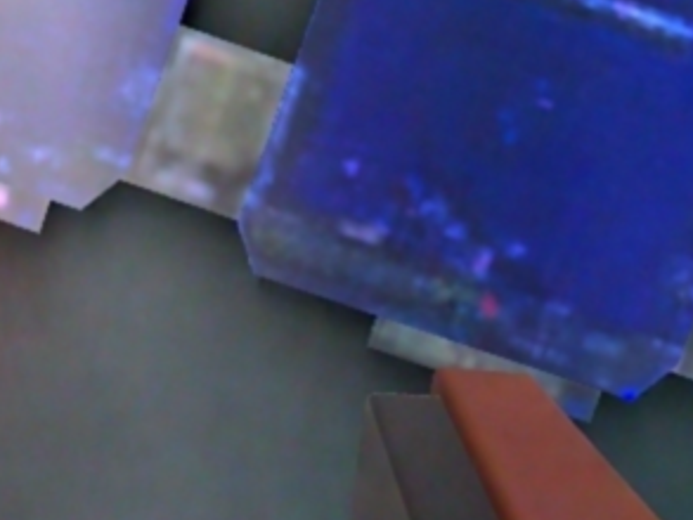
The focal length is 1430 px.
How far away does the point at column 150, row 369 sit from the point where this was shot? about 106 mm
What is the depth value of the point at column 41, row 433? about 105 mm
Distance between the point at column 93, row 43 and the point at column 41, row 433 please about 29 mm
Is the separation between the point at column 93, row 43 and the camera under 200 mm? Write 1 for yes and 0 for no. 1
